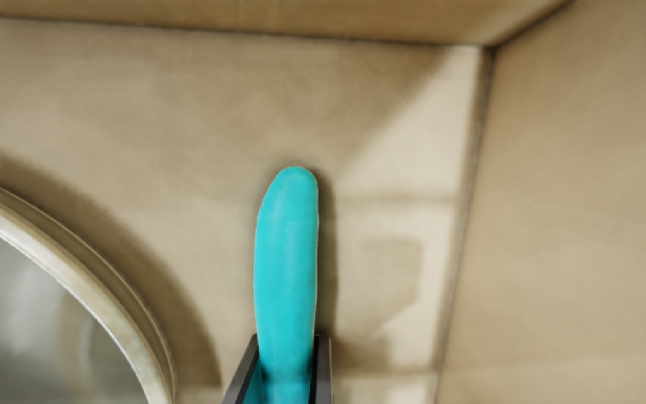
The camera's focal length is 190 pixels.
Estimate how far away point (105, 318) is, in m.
0.051
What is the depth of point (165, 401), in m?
0.061
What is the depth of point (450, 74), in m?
0.060
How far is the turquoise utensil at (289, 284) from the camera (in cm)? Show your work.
Physical size ~ 1.9 cm
Endpoints: (253, 284), (317, 285)
Apparent size = sqrt((317 - 253)**2 + (285 - 284)**2) = 64 px
Distance from the camera = focal length * physical size / apparent size = 190 * 1.9 / 64 = 5.6 cm
